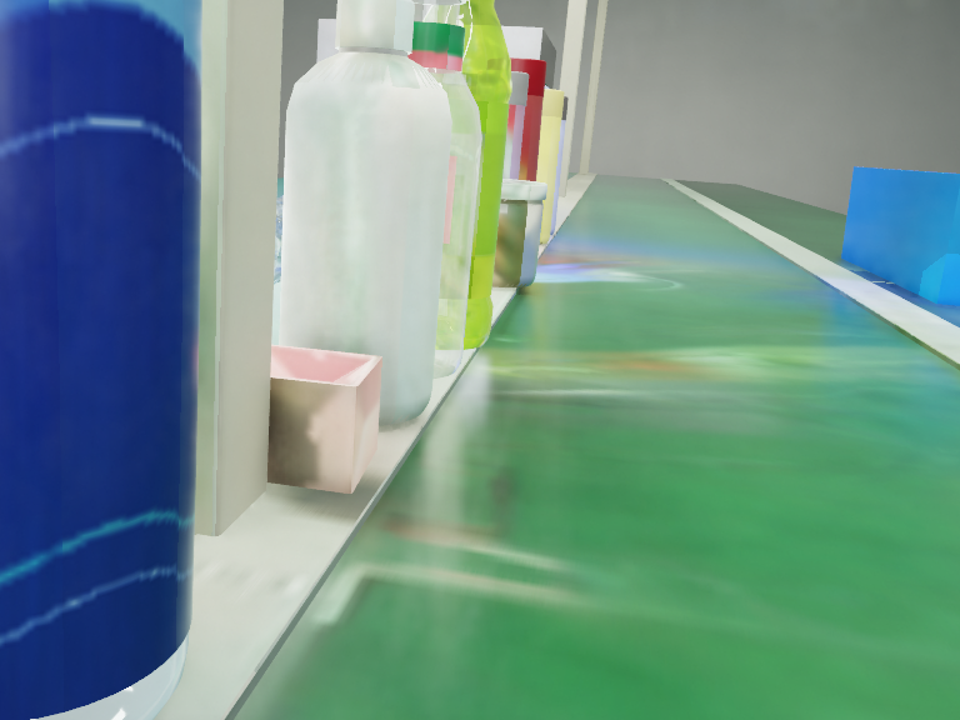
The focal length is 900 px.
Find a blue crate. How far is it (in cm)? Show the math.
Location: (914, 235)
Edge pixels: (937, 303), (946, 172)
Apparent span = sqrt((946 - 937)^2 + (303 - 172)^2) = 131 px
Actual span: about 12.5 cm
Distance from the camera = focal length * actual span / apparent span = 900 * 12.5 / 131 = 85.9 cm
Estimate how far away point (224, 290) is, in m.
0.25
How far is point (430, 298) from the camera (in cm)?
37.2
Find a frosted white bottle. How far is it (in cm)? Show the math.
Location: (346, 119)
Edge pixels: (282, 229), (443, 241)
Apparent span = sqrt((443 - 282)^2 + (241 - 229)^2) = 161 px
Actual span: about 6.6 cm
Distance from the camera = focal length * actual span / apparent span = 900 * 6.6 / 161 = 36.9 cm
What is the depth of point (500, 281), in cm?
74.6
